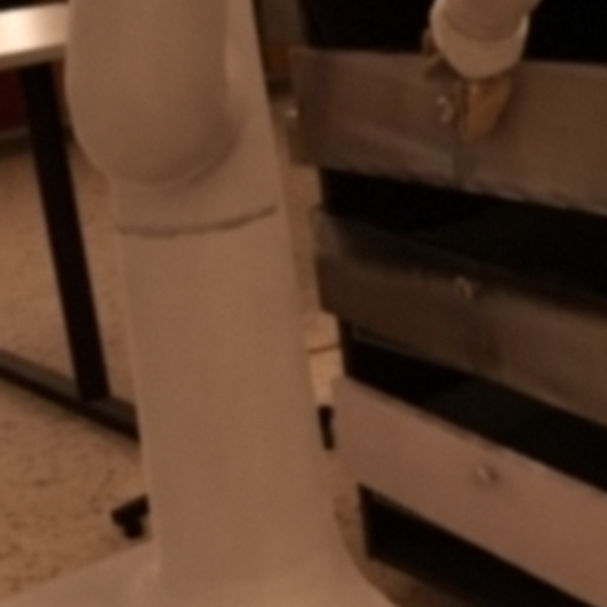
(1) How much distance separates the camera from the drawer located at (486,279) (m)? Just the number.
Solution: 1.49
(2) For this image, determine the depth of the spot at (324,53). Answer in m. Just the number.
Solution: 1.60
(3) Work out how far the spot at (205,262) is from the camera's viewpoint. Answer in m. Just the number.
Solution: 1.20
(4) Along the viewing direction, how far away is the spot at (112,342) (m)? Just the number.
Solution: 3.10
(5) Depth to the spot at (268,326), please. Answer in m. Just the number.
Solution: 1.24
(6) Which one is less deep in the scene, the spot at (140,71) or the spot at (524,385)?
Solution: spot at (140,71)
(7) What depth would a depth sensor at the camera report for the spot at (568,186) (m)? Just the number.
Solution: 1.35
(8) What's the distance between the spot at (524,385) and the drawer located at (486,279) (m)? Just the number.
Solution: 0.12
